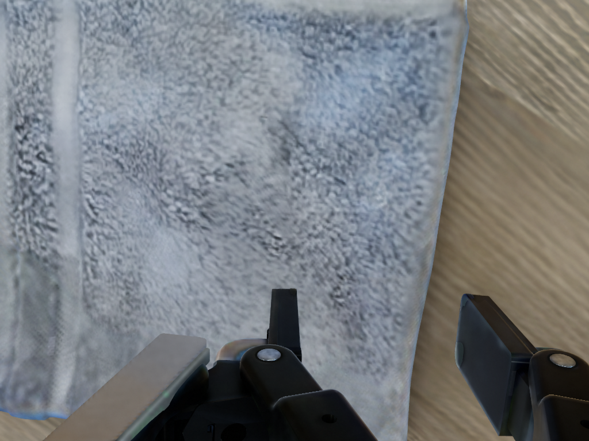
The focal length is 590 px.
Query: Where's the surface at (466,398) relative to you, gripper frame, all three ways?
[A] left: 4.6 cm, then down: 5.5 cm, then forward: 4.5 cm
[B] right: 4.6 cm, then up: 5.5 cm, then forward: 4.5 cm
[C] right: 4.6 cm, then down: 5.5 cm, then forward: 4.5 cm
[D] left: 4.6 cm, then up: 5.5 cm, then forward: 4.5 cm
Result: [C] right: 4.6 cm, then down: 5.5 cm, then forward: 4.5 cm
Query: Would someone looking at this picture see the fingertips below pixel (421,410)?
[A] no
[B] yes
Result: [A] no
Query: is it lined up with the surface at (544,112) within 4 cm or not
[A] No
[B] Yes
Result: [A] No
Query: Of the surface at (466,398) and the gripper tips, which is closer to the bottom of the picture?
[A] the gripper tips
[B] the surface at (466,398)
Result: [B] the surface at (466,398)
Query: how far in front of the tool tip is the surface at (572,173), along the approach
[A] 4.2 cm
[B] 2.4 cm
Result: [A] 4.2 cm
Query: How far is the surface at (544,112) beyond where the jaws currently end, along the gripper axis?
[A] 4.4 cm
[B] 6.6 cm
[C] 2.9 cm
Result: [A] 4.4 cm
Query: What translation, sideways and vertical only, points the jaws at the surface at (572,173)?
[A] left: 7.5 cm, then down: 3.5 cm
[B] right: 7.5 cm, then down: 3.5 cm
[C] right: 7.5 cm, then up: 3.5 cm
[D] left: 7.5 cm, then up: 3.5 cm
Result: [C] right: 7.5 cm, then up: 3.5 cm
